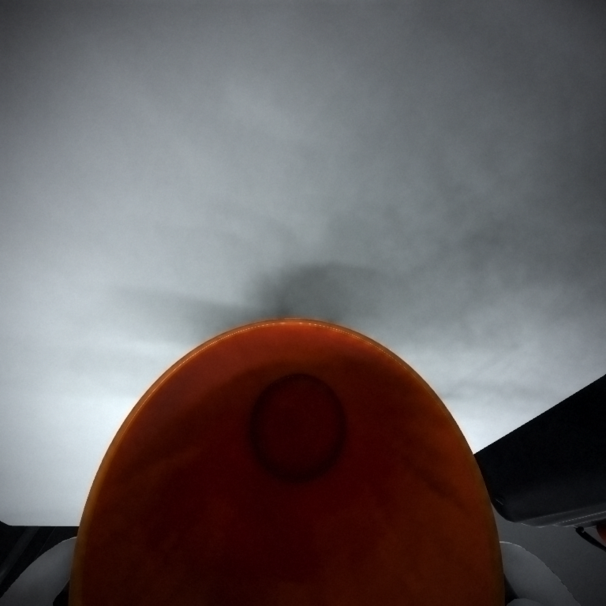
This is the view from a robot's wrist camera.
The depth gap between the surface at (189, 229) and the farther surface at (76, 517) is 23.0 cm.
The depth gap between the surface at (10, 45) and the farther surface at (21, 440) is 12.5 cm.
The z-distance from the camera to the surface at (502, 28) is 6.2 cm.
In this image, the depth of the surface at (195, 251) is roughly 9.6 cm.
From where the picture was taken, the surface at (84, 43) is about 6.0 cm away.
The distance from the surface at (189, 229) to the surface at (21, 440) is 26.9 cm.
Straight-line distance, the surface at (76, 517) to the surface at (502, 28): 63.0 cm.
